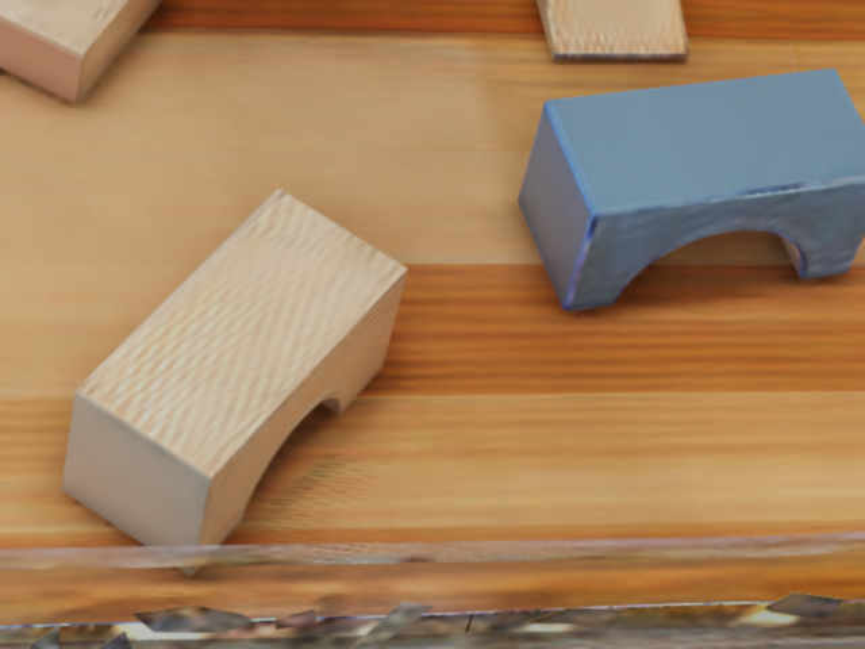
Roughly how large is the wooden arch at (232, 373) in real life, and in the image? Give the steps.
Physical size ≈ 6.7 cm
Edge pixels: (102, 516), (357, 237)
Apparent size = √((357 − 102)² + (516 − 237)²) = 378 px
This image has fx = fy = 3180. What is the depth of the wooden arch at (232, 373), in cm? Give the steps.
Depth = focal length × physical size / apparent size = 3180 × 6.7 / 378 = 56.4 cm
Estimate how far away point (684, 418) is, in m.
0.593
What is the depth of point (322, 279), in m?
0.560
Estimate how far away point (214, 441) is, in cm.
53.3
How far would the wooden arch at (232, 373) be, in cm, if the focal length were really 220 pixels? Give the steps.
Depth = focal length × physical size / apparent size = 220 × 6.7 / 378 = 3.9 cm
